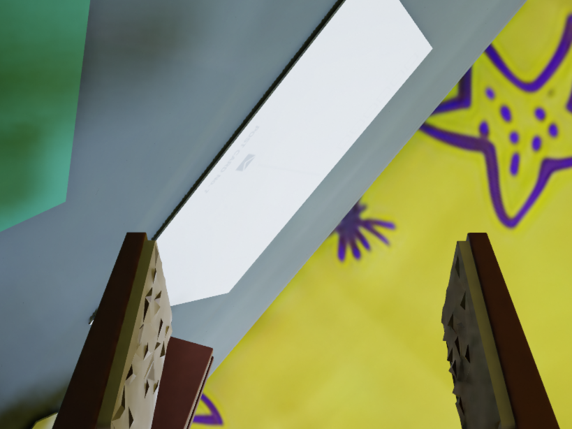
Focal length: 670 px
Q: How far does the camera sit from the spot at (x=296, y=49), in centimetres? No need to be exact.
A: approx. 19 cm
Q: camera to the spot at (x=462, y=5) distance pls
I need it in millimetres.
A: approx. 272 mm
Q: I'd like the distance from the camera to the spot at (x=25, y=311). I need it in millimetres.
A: approx. 188 mm
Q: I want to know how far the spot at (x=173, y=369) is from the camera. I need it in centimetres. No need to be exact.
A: approx. 26 cm
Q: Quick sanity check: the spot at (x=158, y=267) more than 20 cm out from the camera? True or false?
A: false
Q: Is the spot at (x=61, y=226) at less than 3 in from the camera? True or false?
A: false
